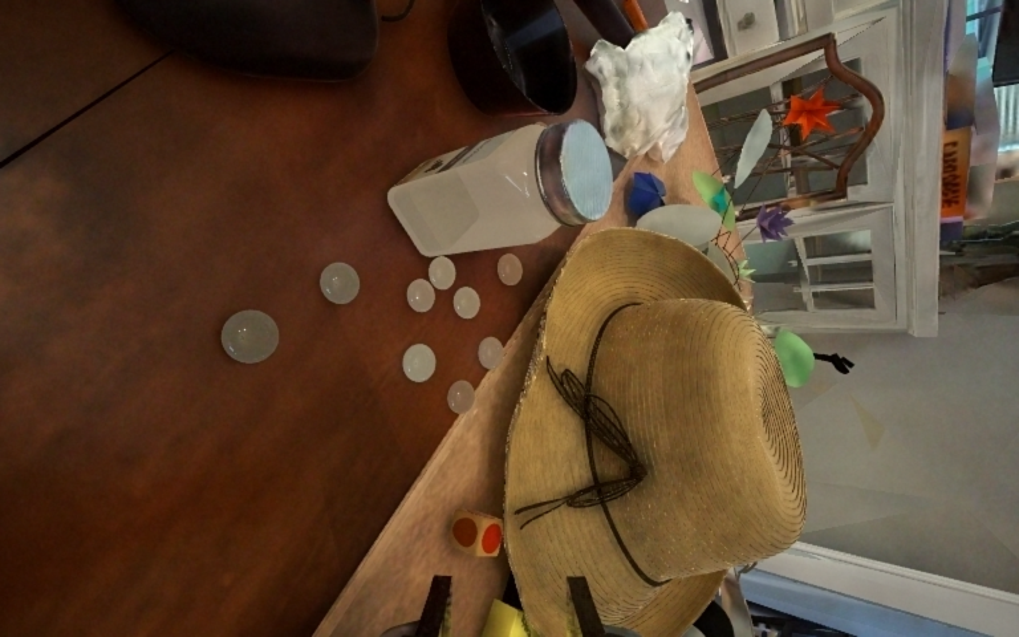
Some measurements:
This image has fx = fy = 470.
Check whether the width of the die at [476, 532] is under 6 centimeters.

yep

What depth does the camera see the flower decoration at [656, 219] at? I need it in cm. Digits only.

43.2

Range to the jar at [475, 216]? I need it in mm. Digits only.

216

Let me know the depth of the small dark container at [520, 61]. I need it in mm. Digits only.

320

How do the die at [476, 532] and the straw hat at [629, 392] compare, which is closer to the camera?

die

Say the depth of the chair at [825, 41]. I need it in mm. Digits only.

1008

